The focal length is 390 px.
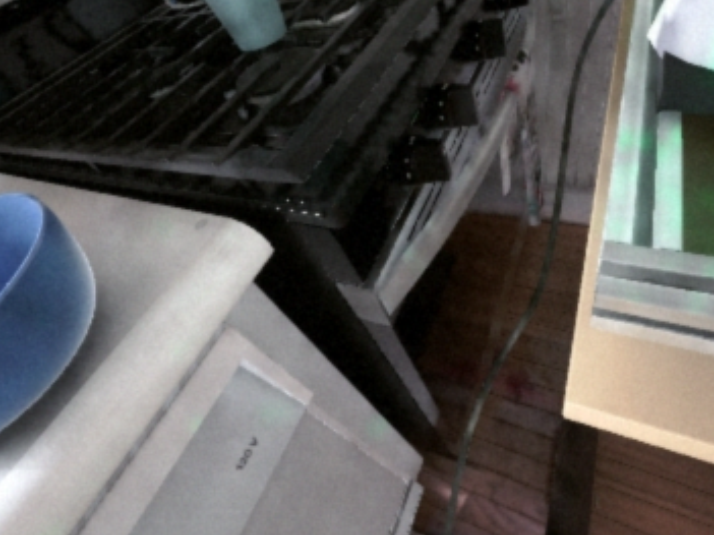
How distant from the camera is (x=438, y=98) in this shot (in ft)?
1.317

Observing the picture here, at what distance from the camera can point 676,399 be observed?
183 millimetres

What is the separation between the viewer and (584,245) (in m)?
1.167

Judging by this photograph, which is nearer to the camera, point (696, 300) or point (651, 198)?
point (696, 300)

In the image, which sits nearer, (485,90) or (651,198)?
(651,198)

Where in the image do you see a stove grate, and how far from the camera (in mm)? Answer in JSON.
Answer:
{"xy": [33, 141], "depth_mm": 445}

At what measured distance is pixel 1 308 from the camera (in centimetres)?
21.1

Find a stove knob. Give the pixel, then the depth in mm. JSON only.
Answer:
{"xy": [456, 104], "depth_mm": 406}

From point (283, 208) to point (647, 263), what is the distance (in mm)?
240

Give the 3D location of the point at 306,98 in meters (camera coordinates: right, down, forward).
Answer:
(-0.052, -0.194, 0.440)

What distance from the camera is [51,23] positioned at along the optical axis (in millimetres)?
601

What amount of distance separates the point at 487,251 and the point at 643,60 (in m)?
0.501

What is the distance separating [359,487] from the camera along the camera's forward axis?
600mm

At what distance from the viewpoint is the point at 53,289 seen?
0.236m

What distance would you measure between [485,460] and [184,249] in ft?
3.012

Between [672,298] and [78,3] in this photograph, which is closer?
[672,298]

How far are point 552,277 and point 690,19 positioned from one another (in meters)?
1.017

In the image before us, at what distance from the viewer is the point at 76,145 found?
401 millimetres

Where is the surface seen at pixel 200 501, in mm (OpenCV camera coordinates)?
(-119, 184, 352)
